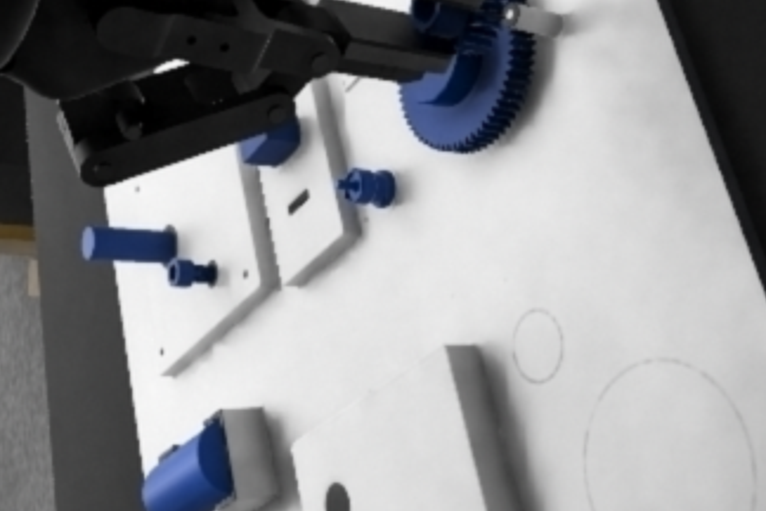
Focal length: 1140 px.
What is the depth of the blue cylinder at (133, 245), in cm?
52.6
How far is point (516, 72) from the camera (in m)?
0.362
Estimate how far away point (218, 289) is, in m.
0.511
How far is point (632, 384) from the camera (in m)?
0.325
